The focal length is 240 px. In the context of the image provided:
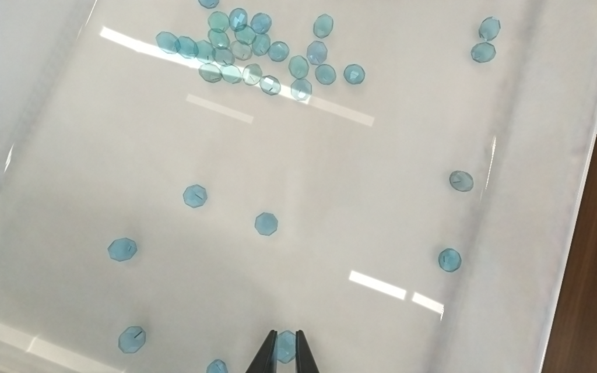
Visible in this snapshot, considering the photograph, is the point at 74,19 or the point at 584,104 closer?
the point at 584,104

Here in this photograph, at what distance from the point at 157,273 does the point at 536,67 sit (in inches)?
8.26

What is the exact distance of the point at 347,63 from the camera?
0.411 feet

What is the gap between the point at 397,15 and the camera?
0.128 metres

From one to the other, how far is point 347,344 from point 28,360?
0.483 ft

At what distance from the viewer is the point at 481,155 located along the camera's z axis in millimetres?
121

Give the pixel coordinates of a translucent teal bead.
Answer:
[264, 42]

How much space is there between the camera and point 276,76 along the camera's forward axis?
0.124 meters

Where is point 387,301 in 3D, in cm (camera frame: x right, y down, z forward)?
(4.3, 5.5, 11.3)

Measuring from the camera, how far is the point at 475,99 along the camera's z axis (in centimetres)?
12.4

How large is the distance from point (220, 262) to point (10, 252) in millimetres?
101

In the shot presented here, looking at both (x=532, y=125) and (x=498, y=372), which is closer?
(x=498, y=372)

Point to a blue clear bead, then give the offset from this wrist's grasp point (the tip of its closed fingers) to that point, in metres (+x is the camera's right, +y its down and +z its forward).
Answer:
[136,335], offset (-0.067, 0.000, 0.007)

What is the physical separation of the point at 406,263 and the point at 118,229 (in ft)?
0.462

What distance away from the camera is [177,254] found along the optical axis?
115 millimetres

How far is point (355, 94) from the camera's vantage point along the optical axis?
124 mm

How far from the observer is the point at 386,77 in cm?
12.5

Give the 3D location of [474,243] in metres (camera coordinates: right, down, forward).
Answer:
(0.084, 0.027, 0.114)

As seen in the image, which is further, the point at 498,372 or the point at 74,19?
the point at 74,19
